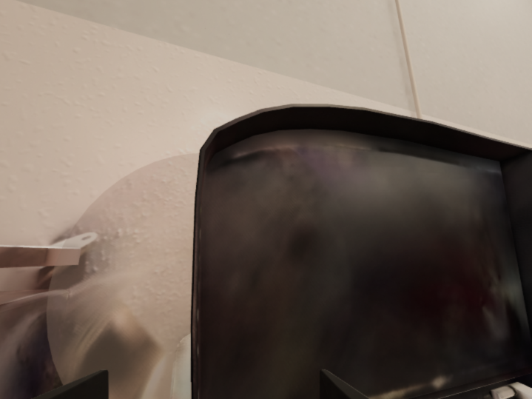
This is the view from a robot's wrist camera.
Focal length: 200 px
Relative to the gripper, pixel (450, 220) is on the right.
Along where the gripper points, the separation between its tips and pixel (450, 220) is 6.1 in.
